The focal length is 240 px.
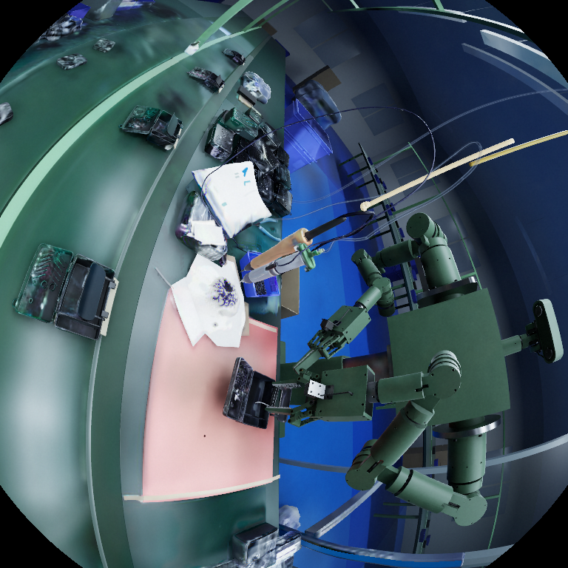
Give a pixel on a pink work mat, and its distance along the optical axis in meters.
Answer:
(224,458), 0.401 meters

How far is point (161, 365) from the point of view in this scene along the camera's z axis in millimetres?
379

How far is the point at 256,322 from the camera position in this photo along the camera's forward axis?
606 millimetres

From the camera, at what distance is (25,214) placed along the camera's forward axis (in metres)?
0.222

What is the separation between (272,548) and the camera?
0.321 meters

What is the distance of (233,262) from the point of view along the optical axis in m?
0.600

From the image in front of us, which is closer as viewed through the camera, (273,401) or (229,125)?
(273,401)

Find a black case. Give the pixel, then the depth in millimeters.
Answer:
(61, 296), 241 millimeters

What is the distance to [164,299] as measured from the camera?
426mm

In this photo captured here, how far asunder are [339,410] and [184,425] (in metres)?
0.284

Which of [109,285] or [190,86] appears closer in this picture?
[109,285]

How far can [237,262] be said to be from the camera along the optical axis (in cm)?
61.6

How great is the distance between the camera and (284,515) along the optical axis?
109.9 centimetres

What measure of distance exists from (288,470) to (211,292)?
1653 millimetres

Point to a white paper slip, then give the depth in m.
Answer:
[204,235], 0.482 m

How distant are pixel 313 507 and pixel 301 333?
1.641 meters

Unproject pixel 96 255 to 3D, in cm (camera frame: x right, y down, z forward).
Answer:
(-33.2, -5.0, 33.2)

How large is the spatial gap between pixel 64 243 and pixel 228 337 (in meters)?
0.384

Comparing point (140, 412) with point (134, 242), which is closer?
point (140, 412)

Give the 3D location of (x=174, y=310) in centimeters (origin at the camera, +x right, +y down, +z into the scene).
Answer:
(-21.4, 5.2, 43.7)
